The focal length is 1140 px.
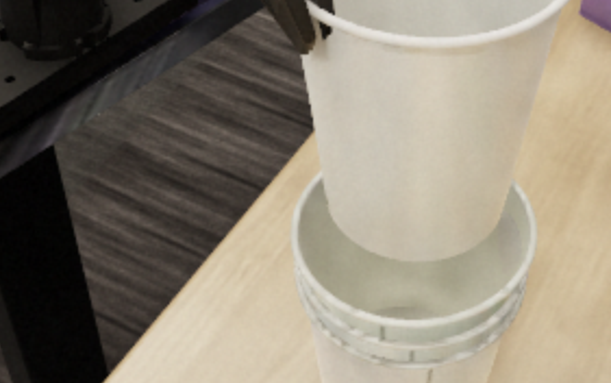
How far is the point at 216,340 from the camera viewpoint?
476mm

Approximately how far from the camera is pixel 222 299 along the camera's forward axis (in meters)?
0.490

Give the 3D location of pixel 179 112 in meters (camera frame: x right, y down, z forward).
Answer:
(-0.216, -0.137, 1.966)

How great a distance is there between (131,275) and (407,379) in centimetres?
140.0

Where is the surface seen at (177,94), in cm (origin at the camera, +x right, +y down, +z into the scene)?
(-22.3, -16.9, 199.5)

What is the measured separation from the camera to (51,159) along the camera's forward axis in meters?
0.951

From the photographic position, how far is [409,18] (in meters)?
0.345

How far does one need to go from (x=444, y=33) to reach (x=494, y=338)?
0.099 meters

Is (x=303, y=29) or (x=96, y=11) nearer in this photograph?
(x=303, y=29)

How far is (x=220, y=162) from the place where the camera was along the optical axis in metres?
1.887

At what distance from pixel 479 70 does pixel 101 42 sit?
1.515 feet

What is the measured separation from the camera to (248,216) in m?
0.520

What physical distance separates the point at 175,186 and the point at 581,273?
1.400m

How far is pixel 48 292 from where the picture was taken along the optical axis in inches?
41.15

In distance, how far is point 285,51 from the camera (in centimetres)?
206.5
